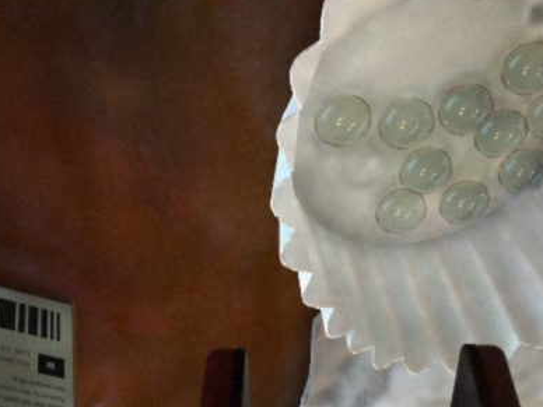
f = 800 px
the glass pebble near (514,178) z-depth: 269 mm.
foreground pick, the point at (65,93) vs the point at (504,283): The point at (65,93).
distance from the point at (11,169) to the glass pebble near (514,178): 162 mm.
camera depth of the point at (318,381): 324 mm.
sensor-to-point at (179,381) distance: 320 mm.
